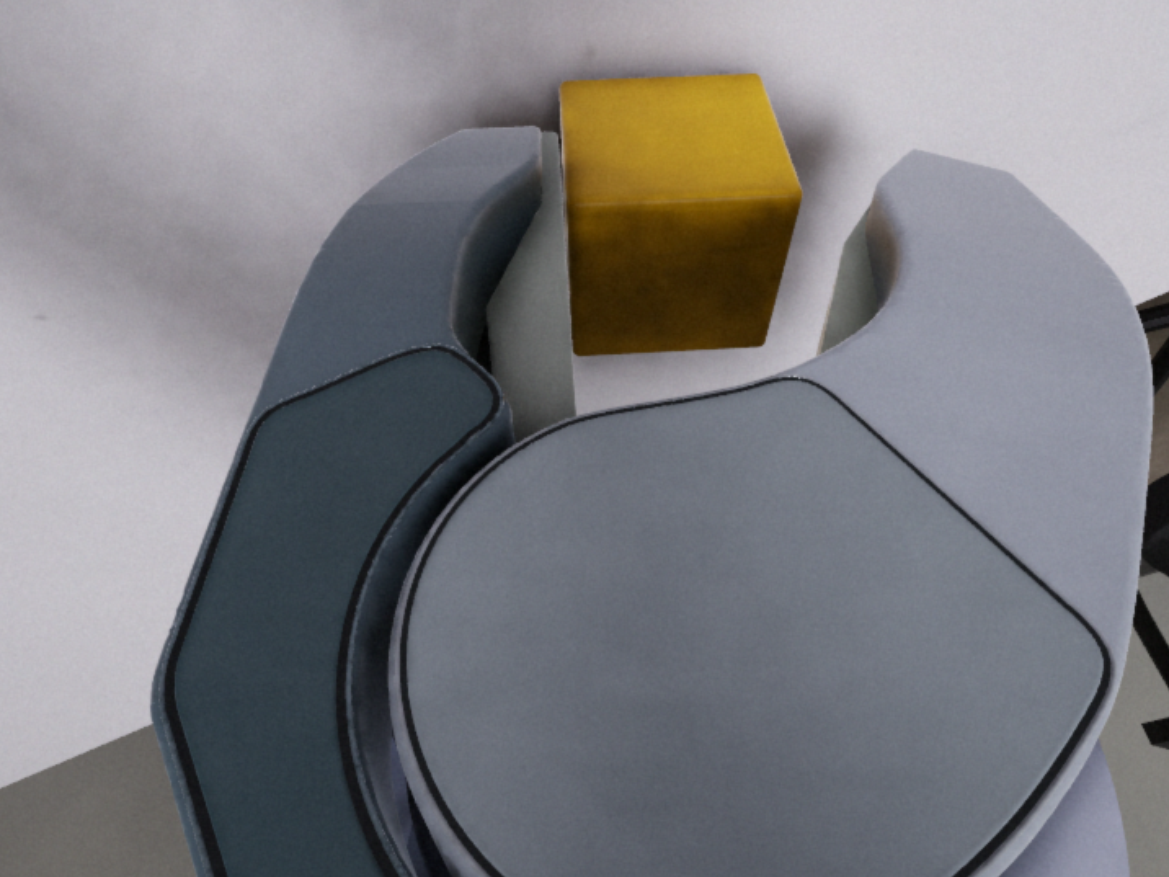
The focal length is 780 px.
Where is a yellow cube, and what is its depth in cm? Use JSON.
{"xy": [691, 183], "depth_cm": 13.4}
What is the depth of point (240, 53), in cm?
14.8
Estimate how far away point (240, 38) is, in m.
0.15
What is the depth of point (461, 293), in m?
0.09
